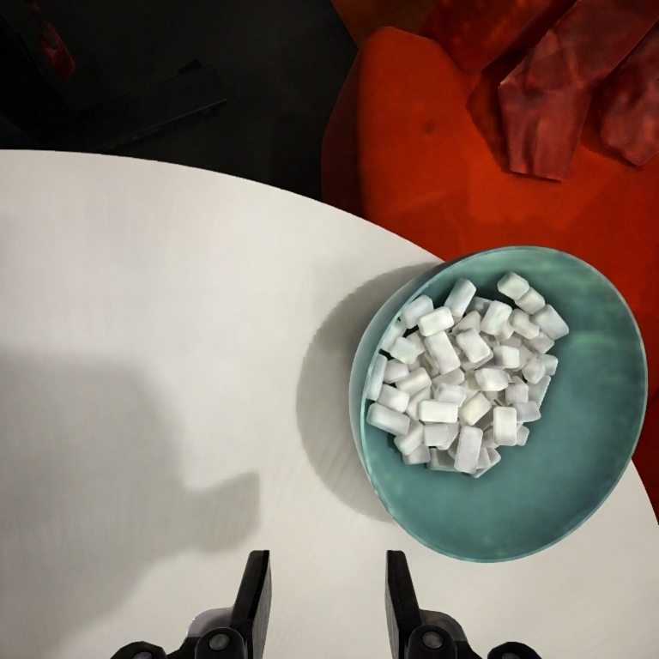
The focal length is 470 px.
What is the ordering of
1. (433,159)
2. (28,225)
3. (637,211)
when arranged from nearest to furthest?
(28,225), (433,159), (637,211)

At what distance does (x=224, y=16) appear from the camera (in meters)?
0.929

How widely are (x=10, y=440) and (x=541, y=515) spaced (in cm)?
29.7

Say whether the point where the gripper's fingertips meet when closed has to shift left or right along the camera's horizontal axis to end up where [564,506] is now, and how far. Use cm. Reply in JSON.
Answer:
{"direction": "right", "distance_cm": 13.9}

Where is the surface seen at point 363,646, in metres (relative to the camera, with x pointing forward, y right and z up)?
(0.317, 0.023, -0.213)

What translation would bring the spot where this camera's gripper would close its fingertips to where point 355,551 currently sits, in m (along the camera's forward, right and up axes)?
(0.139, 0.018, -0.058)

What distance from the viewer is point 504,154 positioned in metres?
0.644

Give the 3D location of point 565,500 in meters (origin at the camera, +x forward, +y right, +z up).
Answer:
(0.280, 0.140, -0.101)

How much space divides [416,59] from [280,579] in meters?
0.614

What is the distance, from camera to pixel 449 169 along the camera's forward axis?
24.72 inches

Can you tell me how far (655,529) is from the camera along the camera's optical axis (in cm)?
37.8

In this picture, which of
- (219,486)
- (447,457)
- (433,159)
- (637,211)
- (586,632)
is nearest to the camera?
(219,486)

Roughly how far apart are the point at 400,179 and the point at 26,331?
49.1 cm

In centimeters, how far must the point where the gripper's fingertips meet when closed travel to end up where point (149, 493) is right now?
14.2

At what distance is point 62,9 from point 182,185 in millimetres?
883

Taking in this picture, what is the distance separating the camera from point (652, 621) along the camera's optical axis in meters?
0.390

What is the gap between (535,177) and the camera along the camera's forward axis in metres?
0.659

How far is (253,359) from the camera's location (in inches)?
10.79

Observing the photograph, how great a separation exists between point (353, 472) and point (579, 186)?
59.1 cm

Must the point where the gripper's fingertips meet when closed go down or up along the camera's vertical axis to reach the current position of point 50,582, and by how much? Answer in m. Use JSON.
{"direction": "down", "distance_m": 0.052}

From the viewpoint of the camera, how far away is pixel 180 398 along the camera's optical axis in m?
0.266

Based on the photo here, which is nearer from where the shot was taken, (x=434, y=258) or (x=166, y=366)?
(x=166, y=366)

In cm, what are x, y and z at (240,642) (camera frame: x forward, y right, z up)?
(12.0, -2.3, -8.0)

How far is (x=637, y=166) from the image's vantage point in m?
0.705

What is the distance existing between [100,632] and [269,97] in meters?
0.955

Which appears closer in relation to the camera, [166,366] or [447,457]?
[166,366]
